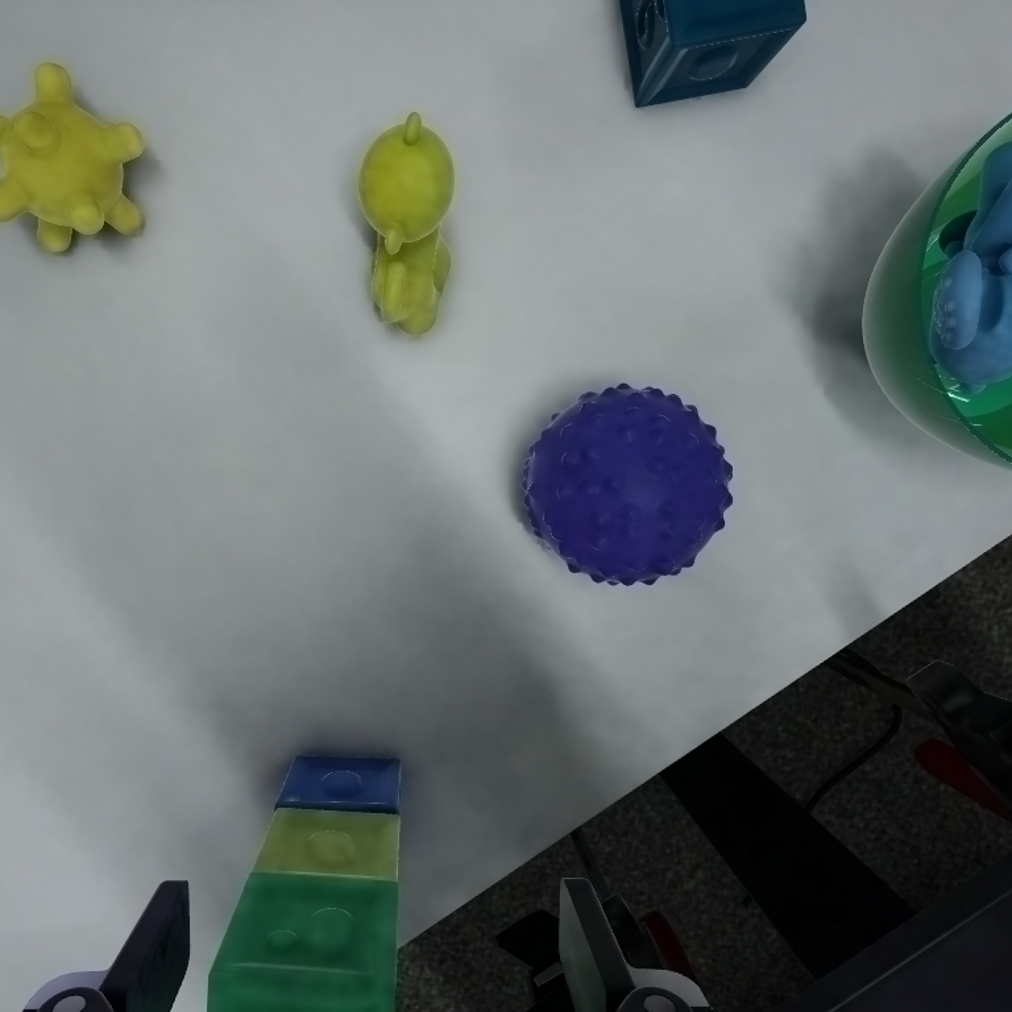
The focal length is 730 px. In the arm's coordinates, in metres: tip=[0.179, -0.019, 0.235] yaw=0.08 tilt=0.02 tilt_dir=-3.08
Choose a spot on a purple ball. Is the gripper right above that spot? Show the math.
Purple ball: pixel (647, 484)
Where the gripper would land: (398, 670)
Error right in the image ≈ 0.096 m
Error up in the image ≈ 0.097 m
Image right, in the arm's axes = (cos(yaw), sin(yaw)) = (cos(0.08), sin(0.08)) = (0.997, 0.080)
Image up, in the arm's axes = (-sin(yaw), cos(yaw)) = (-0.080, 0.997)
Move = error right * image right + error up * image up = 0.096 * (0.997, 0.080) + 0.097 * (-0.080, 0.997) = (0.088, 0.104) m
Goal = tip + move = (0.179, -0.019) + (0.088, 0.104) = (0.267, 0.085) m
Length of the move = sqrt(0.088^2 + 0.104^2) = 0.136 m
Lined up (within 0.02 m)? 0.136 >= 0.02, so no
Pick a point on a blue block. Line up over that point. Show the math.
Blue block: pixel (372, 793)
Where the gripper would land: (398, 670)
Error right in the image ≈ -0.012 m
Error up in the image ≈ -0.047 m
Image right, in the arm's axes = (cos(yaw), sin(yaw)) = (cos(0.08), sin(0.08)) = (0.997, 0.080)
Image up, in the arm's axes = (-sin(yaw), cos(yaw)) = (-0.080, 0.997)
Move = error right * image right + error up * image up = -0.012 * (0.997, 0.080) + (-0.047) * (-0.080, 0.997) = (-0.008, -0.048) m
Goal = tip + move = (0.179, -0.019) + (-0.008, -0.048) = (0.171, -0.067) m
Length of the move = sqrt((-0.008)^2 + (-0.048)^2) = 0.049 m
Lined up to begin with (within 0.02 m)? 0.049 >= 0.02, so no
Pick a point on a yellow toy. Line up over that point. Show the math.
Yellow toy: pixel (410, 175)
Where the gripper would land: (398, 670)
Error right in the image ≈ 0.007 m
Error up in the image ≈ 0.213 m
Image right, in the arm's axes = (cos(yaw), sin(yaw)) = (cos(0.08), sin(0.08)) = (0.997, 0.080)
Image up, in the arm's axes = (-sin(yaw), cos(yaw)) = (-0.080, 0.997)
Move = error right * image right + error up * image up = 0.007 * (0.997, 0.080) + 0.213 * (-0.080, 0.997) = (-0.010, 0.213) m
Goal = tip + move = (0.179, -0.019) + (-0.010, 0.213) = (0.169, 0.194) m
Length of the move = sqrt((-0.010)^2 + 0.213^2) = 0.213 m
Lined up to begin with (within 0.02 m)? 0.213 >= 0.02, so no
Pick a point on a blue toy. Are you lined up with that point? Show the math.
Blue toy: pixel (984, 289)
Where the gripper would land: (398, 670)
Error right in the image ≈ 0.213 m
Error up in the image ≈ 0.167 m
Image right, in the arm's axes = (cos(yaw), sin(yaw)) = (cos(0.08), sin(0.08)) = (0.997, 0.080)
Image up, in the arm's axes = (-sin(yaw), cos(yaw)) = (-0.080, 0.997)
Move = error right * image right + error up * image up = 0.213 * (0.997, 0.080) + 0.167 * (-0.080, 0.997) = (0.199, 0.184) m
Goal = tip + move = (0.179, -0.019) + (0.199, 0.184) = (0.378, 0.165) m
Length of the move = sqrt(0.199^2 + 0.184^2) = 0.271 m
Lined up (within 0.02 m)? 0.271 >= 0.02, so no
